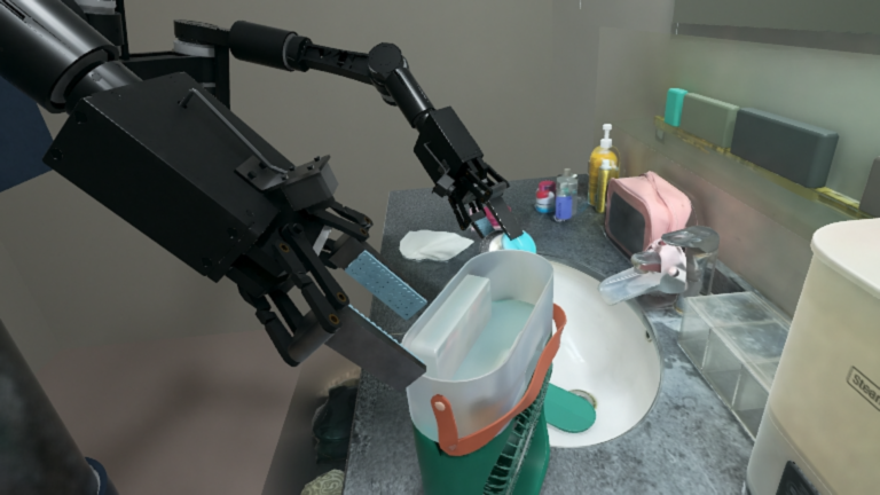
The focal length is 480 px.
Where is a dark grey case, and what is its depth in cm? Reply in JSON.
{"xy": [762, 130], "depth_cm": 66.1}
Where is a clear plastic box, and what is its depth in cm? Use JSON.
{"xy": [744, 331], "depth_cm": 62.0}
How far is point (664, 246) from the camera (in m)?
0.734
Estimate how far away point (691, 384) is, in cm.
65.3
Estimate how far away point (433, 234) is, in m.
1.146
